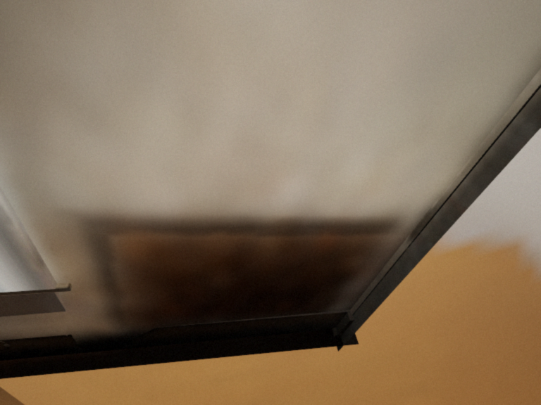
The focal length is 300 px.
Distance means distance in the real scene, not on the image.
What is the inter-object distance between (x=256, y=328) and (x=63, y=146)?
970 mm

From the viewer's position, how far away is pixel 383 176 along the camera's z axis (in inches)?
28.06

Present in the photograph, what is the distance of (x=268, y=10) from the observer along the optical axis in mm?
430

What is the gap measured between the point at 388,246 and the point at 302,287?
1.047 ft

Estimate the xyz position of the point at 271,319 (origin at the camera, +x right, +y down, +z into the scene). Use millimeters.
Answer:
(4, 462, 1177)

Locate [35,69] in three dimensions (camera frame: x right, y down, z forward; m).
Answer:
(-0.341, -0.194, 0.434)

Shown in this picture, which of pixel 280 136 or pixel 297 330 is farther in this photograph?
pixel 297 330

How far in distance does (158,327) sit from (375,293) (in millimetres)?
790

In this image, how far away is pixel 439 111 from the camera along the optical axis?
23.86 inches

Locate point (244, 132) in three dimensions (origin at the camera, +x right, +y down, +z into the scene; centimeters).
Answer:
(-4.8, -13.2, 56.3)

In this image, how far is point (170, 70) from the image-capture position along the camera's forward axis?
0.465 metres

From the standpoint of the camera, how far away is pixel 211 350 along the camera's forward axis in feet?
3.924

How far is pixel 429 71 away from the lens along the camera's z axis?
538mm

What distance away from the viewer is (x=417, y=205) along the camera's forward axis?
821 millimetres

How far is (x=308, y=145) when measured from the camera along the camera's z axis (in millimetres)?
609

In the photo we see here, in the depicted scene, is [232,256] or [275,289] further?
[275,289]

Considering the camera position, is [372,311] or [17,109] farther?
[372,311]

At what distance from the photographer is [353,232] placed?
858mm

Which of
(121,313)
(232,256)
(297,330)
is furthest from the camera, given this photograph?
(297,330)

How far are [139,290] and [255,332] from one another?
1.832 feet

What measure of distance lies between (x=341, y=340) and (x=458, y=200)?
865 mm

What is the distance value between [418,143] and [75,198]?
0.733m

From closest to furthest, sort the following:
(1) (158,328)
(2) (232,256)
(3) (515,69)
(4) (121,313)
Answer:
(3) (515,69)
(2) (232,256)
(4) (121,313)
(1) (158,328)
